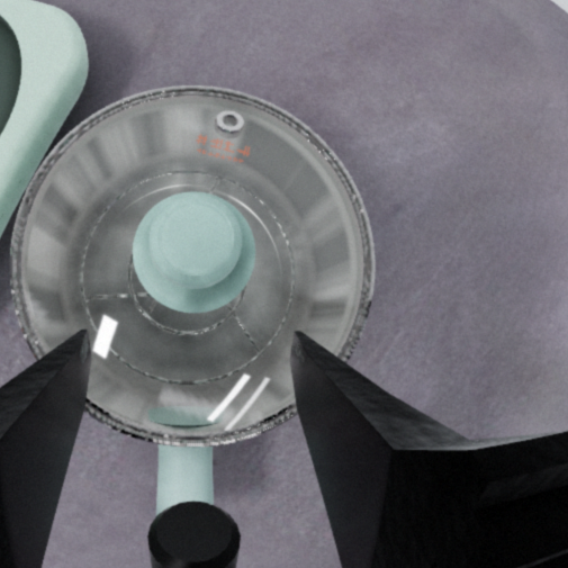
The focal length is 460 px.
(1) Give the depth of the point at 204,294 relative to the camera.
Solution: About 0.175 meters from the camera.
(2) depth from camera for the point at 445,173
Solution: Roughly 0.337 meters.
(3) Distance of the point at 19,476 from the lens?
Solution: The depth is 0.073 meters.
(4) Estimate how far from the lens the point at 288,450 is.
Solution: Looks like 0.292 meters.
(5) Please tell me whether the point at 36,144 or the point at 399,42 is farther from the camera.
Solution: The more distant is the point at 399,42.
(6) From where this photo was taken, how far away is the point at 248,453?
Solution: It's 0.286 meters away.
